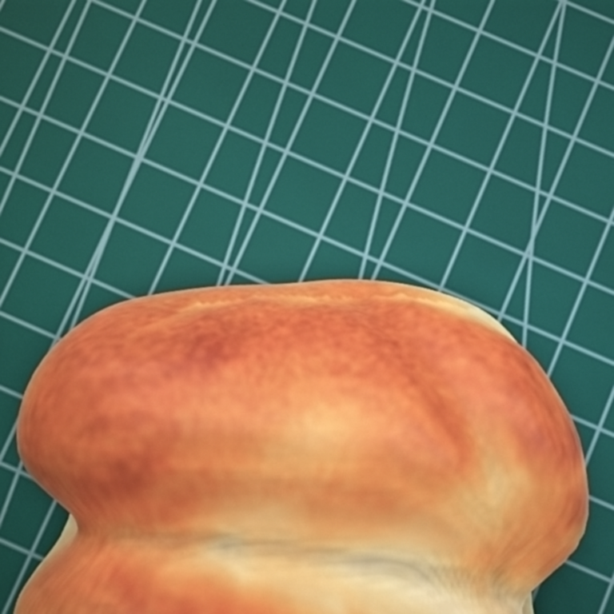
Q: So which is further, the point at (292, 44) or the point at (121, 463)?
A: The point at (292, 44).
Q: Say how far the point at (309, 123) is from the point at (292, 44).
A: 1.3 cm.
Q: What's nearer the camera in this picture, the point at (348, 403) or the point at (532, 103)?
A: The point at (348, 403).
